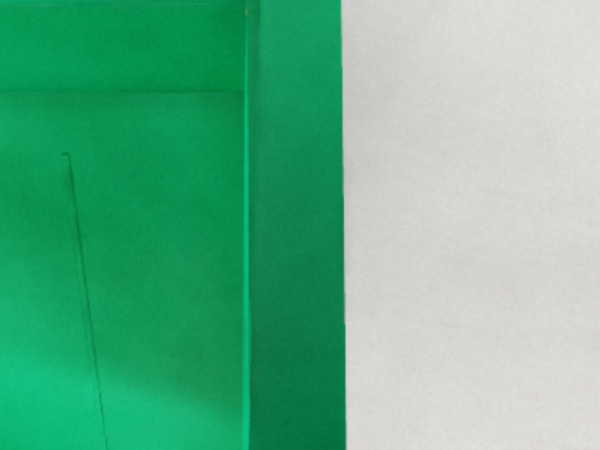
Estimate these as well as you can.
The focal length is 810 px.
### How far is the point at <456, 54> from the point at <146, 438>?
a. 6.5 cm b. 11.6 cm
b. 11.6 cm

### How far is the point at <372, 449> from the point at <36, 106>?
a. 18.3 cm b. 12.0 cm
a. 18.3 cm

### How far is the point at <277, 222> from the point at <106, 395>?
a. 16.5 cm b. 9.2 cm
b. 9.2 cm

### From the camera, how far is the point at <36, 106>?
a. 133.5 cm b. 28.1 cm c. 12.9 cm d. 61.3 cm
c. 12.9 cm

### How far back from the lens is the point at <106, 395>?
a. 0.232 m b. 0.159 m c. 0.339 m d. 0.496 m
b. 0.159 m

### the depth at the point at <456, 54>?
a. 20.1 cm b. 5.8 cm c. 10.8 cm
a. 20.1 cm

